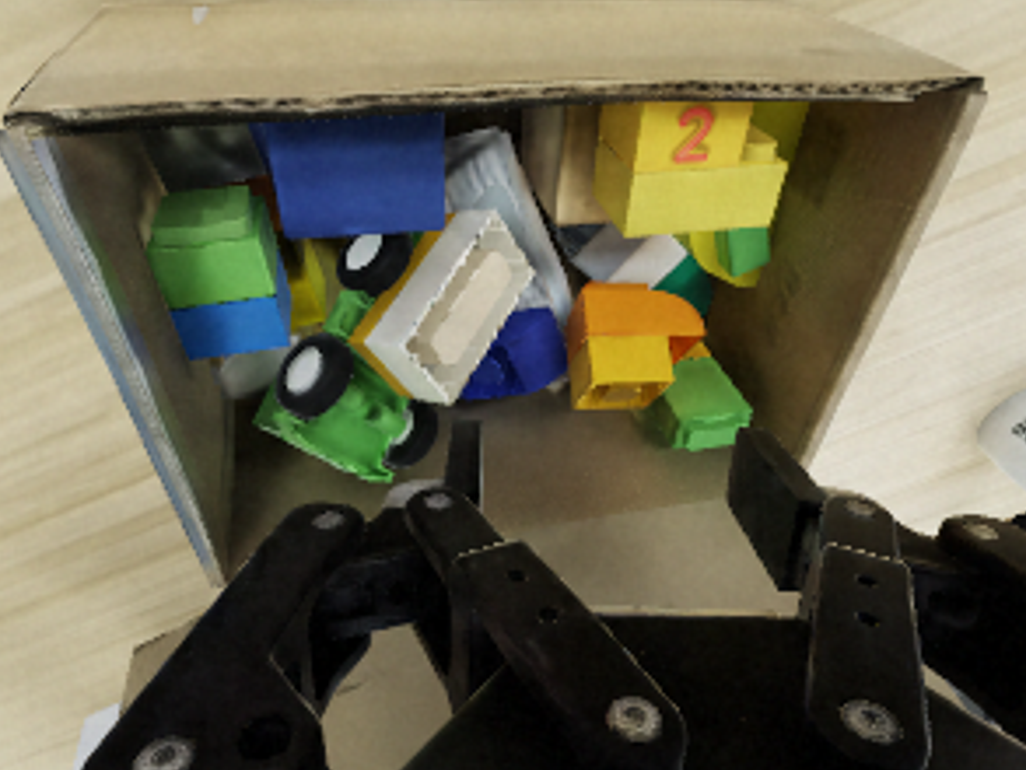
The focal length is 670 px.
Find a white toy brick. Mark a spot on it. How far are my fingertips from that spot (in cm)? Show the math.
Where the fingertips would meet: pixel (608, 450), depth ≈ 17.1 cm
White toy brick: pixel (477, 274), depth ≈ 23.4 cm
Ahead = object depth - fingertip depth = 23.4 - 17.1 = 6.3 cm
Right of the fingertips ≈ -3.5 cm
Down from the fingertips ≈ -5.8 cm
Total distance = √(ahead² + right² + down²) = √(6.3² + (-3.5)² + (-5.8)²) = 9.3 cm
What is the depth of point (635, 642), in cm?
9.1
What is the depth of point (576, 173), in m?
0.215
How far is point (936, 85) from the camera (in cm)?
17.3
